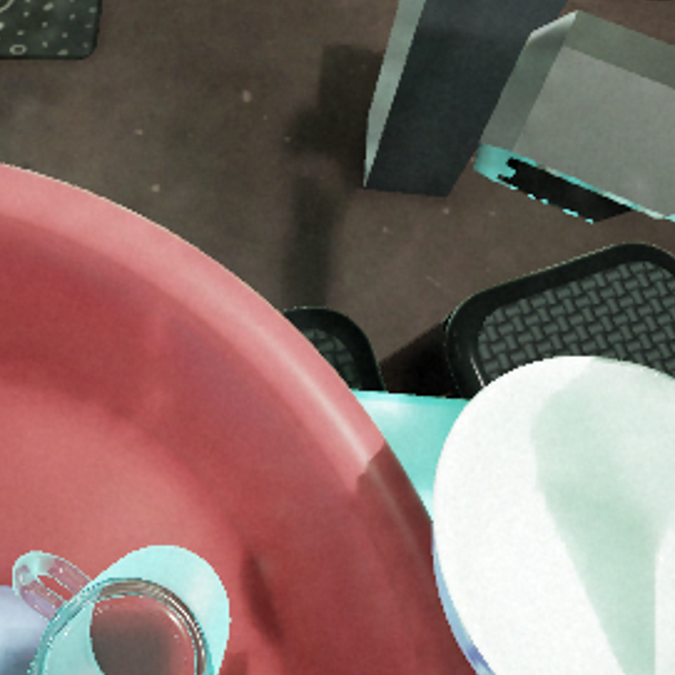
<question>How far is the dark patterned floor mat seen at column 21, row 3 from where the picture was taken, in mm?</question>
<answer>Depth: 1131 millimetres.</answer>
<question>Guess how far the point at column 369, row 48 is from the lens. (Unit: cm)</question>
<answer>Its depth is about 118.3 centimetres.</answer>
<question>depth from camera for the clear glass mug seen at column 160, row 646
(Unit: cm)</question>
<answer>Approximately 24.9 centimetres.</answer>
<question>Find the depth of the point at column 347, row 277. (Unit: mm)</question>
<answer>Around 1091 millimetres.</answer>
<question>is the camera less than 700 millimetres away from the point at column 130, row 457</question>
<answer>Yes</answer>
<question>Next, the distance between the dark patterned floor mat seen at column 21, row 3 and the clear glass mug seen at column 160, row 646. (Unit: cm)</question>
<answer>I'd say 122.7 centimetres.</answer>
